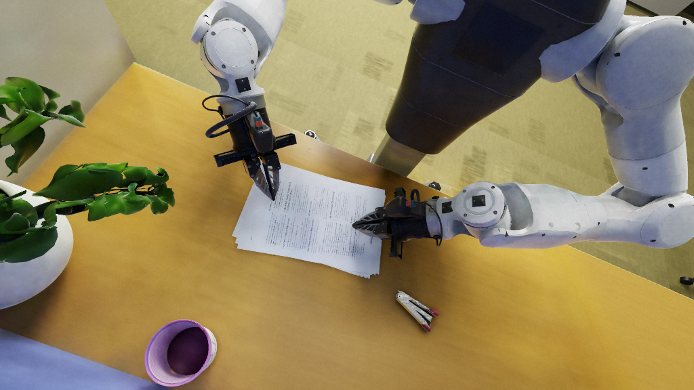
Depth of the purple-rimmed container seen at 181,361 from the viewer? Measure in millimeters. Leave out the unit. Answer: 533
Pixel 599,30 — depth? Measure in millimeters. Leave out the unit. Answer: 402
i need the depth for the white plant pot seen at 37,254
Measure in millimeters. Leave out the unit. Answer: 271
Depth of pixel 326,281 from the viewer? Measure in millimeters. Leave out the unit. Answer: 644
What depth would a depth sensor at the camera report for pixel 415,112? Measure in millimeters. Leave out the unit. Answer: 615
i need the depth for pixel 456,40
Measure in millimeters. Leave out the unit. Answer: 458
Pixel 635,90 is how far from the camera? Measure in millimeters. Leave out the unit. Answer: 431
